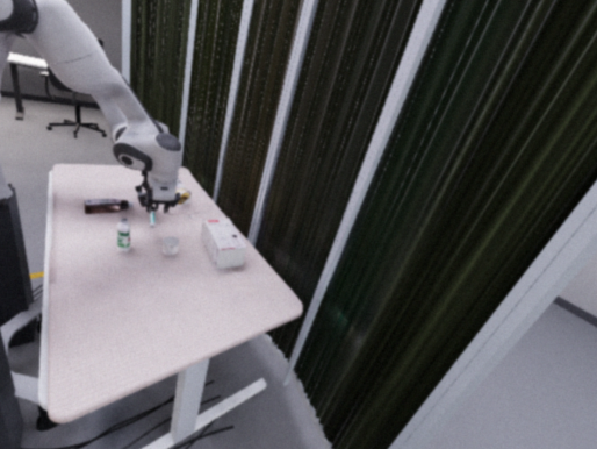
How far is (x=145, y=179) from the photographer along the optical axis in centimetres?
98.2

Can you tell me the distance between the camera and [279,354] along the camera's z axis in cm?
140.1

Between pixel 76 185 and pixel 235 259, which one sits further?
pixel 76 185

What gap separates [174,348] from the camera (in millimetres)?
648

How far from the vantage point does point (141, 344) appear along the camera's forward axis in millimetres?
631

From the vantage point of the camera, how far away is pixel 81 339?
1.974 ft

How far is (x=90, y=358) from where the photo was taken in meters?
0.574

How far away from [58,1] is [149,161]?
366 millimetres

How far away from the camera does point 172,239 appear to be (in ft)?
2.996

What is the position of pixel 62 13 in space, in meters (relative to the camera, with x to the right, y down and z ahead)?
(-0.474, -0.420, 0.473)

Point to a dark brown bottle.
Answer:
(106,207)

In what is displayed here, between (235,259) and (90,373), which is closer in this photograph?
(90,373)

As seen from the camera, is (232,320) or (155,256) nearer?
(232,320)

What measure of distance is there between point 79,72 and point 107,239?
1.803 feet

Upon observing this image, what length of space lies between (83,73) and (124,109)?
18.8 cm

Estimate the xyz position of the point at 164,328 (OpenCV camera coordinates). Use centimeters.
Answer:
(-34.8, 26.0, 68.1)

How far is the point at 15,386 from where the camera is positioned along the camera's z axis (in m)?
0.914

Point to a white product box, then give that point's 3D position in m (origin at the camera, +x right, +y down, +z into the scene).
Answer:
(227, 248), at (-0.253, 0.076, 0.897)

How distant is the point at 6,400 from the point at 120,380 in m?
0.613
